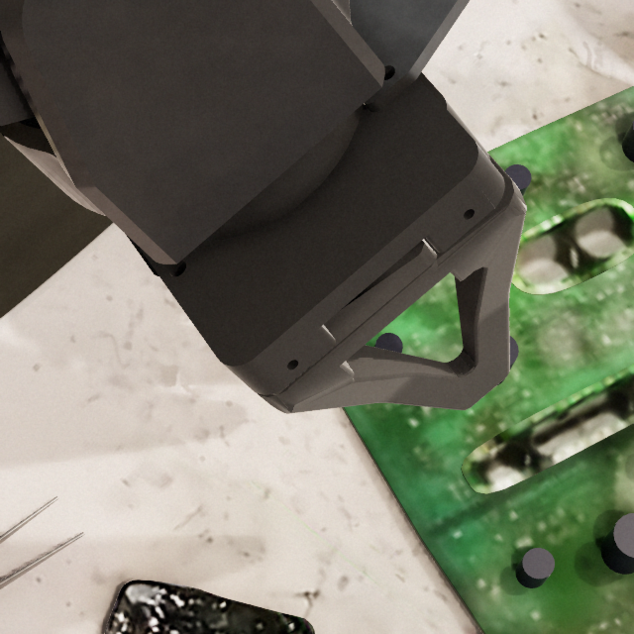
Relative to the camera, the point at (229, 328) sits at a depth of 0.477 metres.
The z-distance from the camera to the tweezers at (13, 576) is 0.588 metres.
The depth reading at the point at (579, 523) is 0.620 metres.
